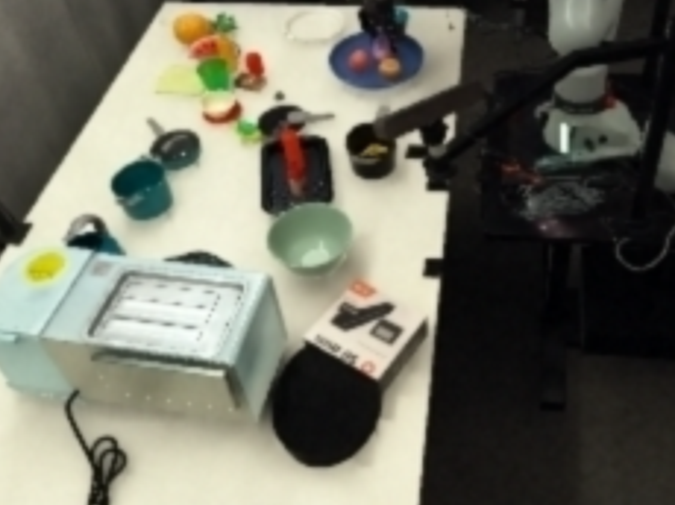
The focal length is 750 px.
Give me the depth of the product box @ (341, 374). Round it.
4 ft
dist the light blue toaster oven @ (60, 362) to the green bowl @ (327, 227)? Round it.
2 ft
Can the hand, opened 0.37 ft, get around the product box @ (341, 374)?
No
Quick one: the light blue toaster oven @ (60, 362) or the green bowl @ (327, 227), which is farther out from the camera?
The green bowl
